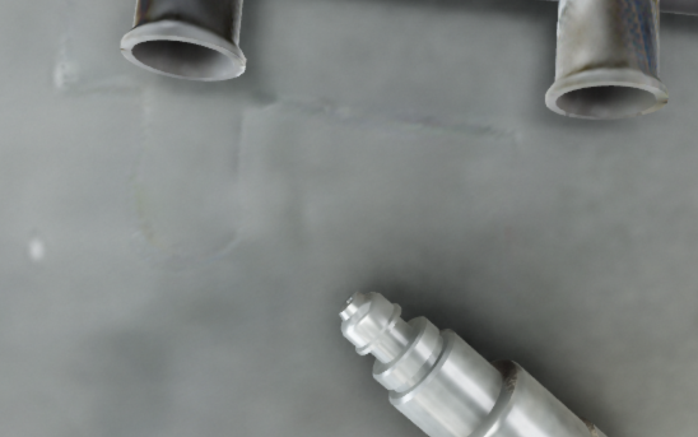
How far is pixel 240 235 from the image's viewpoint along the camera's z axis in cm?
14.2

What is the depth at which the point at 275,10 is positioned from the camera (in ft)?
0.443

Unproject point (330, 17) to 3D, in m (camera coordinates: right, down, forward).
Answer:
(-0.003, -0.035, 0.135)

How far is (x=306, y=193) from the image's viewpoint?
141mm

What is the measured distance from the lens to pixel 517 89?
13.9 cm

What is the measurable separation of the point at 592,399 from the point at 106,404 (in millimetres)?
92

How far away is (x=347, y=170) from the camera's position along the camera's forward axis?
140 mm

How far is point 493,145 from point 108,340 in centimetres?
7.9

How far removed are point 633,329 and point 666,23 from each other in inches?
2.23

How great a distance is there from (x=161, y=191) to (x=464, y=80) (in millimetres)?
57

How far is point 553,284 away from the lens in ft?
0.476

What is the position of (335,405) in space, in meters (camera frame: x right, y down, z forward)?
(-0.002, 0.036, 0.148)

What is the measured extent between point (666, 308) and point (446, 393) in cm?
5.0

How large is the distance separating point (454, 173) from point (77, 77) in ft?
0.224

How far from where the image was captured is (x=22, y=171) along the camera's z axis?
13.9 centimetres

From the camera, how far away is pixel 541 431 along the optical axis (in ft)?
0.416

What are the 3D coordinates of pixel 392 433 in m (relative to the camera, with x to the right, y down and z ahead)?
(0.008, 0.041, 0.149)

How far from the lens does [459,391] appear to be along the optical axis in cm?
12.7
